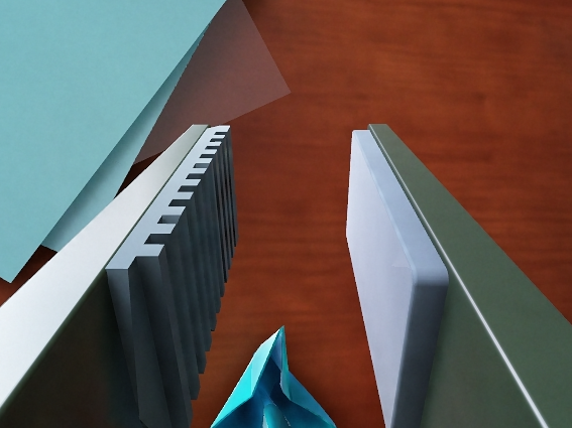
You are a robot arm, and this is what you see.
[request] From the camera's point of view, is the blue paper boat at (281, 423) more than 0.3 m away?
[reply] no
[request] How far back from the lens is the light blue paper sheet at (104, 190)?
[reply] about 0.146 m
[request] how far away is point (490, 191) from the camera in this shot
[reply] about 0.182 m
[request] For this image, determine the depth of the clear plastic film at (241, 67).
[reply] about 0.164 m
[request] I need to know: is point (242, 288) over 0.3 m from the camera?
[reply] no
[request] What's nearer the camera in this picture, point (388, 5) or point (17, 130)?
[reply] point (17, 130)
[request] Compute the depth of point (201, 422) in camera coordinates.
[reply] about 0.148 m
